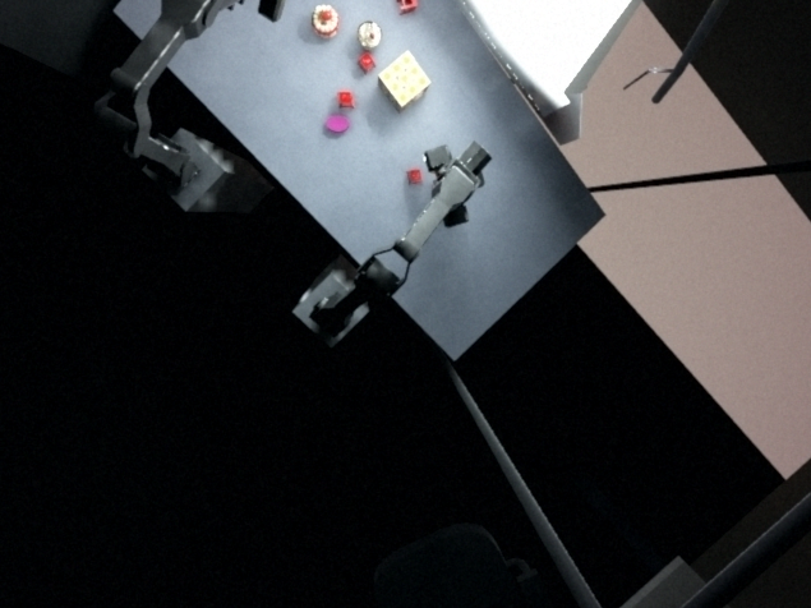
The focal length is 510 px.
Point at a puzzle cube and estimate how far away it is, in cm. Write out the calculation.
Location: (400, 90)
Edges: (389, 65), (417, 99)
Apparent size = √((417 - 389)² + (99 - 65)²) = 44 px
Actual size ≈ 10.0 cm
Depth = focal length · actual size / apparent size = 510 · 10.0 / 44 = 115.9 cm
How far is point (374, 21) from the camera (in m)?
1.225
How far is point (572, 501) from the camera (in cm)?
234.2
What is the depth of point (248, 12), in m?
1.199
